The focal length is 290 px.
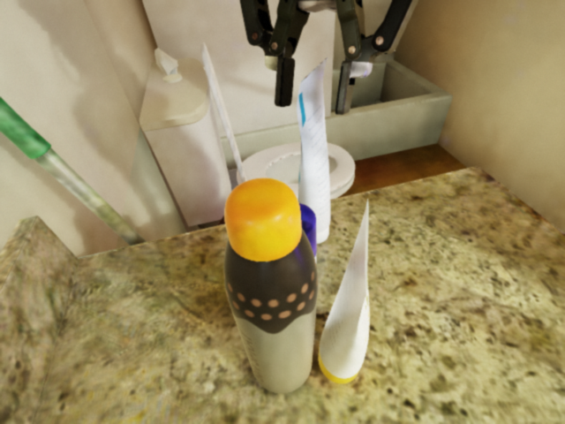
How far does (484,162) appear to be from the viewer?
1632 millimetres

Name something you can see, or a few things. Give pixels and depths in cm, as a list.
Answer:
- bottle (259, 247): 12.0 cm
- white tube (343, 368): 19.9 cm

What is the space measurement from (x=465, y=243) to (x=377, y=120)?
152.9 centimetres

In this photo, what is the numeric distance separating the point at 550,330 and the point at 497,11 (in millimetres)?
1704

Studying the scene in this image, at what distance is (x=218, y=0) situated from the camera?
1.17m

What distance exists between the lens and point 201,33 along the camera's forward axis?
1.23 m

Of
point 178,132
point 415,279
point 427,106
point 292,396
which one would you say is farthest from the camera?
point 427,106

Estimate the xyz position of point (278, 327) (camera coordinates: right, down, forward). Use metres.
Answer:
(-0.002, 0.059, 0.151)

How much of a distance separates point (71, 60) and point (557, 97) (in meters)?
1.66

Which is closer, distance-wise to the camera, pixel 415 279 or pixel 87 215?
pixel 415 279

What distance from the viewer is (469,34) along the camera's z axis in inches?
60.78

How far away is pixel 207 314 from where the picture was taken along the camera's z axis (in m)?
0.29

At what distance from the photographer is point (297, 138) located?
65.24 inches

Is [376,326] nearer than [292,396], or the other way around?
[292,396]

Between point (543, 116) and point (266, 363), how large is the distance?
166.0cm

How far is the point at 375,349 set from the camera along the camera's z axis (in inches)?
10.19

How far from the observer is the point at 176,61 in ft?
3.50

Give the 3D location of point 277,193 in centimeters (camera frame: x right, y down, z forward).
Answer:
(-0.2, -0.8, 12.1)
